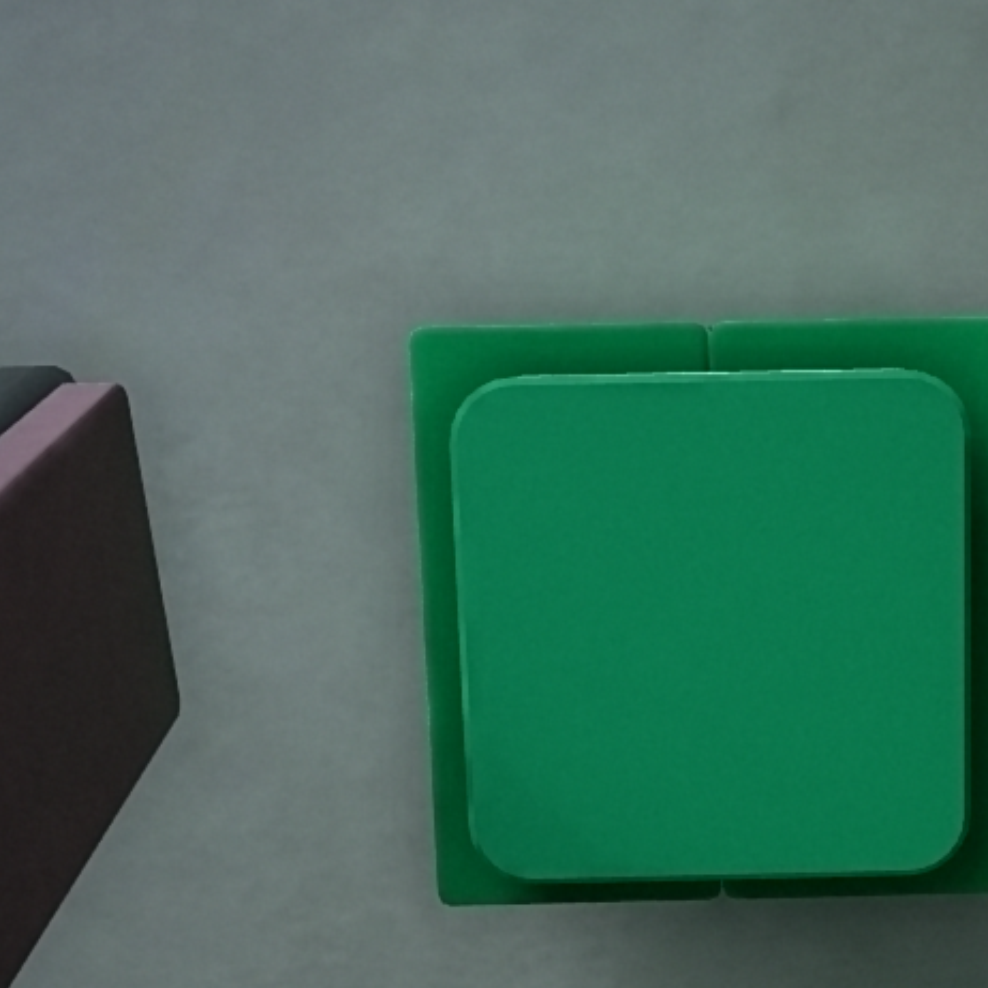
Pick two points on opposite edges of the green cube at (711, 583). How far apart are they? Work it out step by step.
Physical size ≈ 3.1 cm
Edge pixels: (707, 327), (718, 895)
Size in pixels = √((718 − 707)² + (895 − 327)²) = 568 px
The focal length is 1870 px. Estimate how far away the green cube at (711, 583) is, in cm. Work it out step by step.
Depth = focal length × physical size / size in pixels = 1870 × 3.1 / 568 = 10.2 cm
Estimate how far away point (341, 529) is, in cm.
13.9
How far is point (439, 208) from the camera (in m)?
0.135
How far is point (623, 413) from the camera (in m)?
0.095
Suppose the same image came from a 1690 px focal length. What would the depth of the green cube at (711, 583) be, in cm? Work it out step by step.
Depth = focal length × physical size / size in pixels = 1690 × 3.1 / 568 = 9.2 cm
